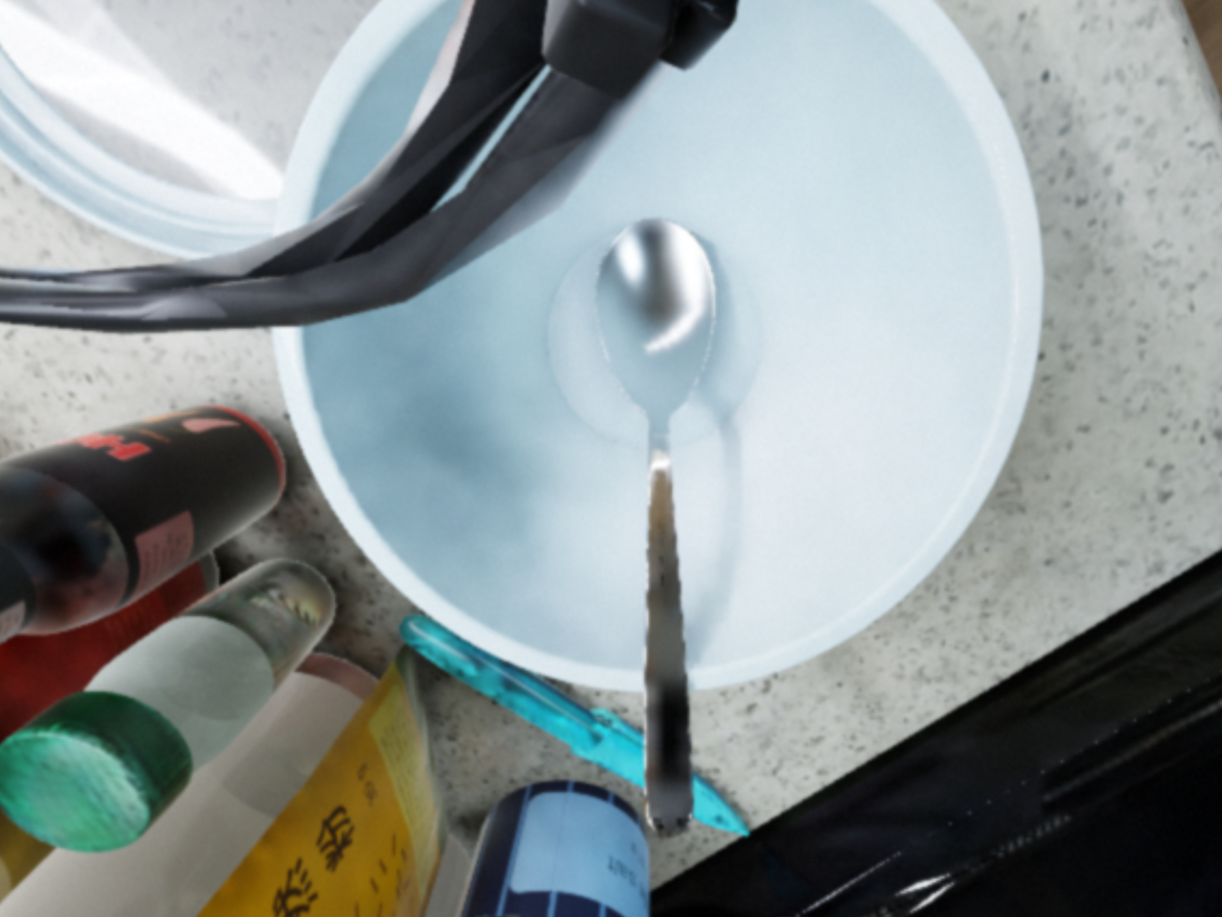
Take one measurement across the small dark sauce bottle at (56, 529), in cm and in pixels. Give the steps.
Actual size ≈ 4.6 cm
Opposite edges: (25, 451), (92, 620)
Size in pixels = √((92 - 25)² + (620 - 451)²) = 182 px
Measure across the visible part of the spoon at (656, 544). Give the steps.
Actual size ≈ 19.4 cm
Opposite edges: (656, 216), (656, 833)
Size in pixels = 833 - 216 = 617 px
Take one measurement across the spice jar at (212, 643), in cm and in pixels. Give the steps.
Actual size ≈ 4.0 cm
Opposite edges: (181, 612), (269, 699)
Size in pixels = √((269 - 181)² + (699 - 612)²) = 124 px
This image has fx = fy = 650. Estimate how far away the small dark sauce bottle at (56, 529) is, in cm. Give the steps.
Depth = focal length × actual size / size in pixels = 650 × 4.6 / 182 = 16.4 cm
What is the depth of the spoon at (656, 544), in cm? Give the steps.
Depth = focal length × actual size / size in pixels = 650 × 19.4 / 617 = 20.4 cm
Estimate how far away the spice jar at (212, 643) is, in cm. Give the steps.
Depth = focal length × actual size / size in pixels = 650 × 4.0 / 124 = 21.0 cm
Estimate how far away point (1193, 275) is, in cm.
22.8
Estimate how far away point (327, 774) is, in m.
0.213
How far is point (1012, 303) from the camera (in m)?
0.155
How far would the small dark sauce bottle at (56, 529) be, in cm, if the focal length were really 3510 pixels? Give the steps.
Depth = focal length × actual size / size in pixels = 3510 × 4.6 / 182 = 88.7 cm
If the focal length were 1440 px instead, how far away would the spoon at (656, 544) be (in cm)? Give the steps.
Depth = focal length × actual size / size in pixels = 1440 × 19.4 / 617 = 45.3 cm
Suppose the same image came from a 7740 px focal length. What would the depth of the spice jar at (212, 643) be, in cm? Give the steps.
Depth = focal length × actual size / size in pixels = 7740 × 4.0 / 124 = 249.7 cm
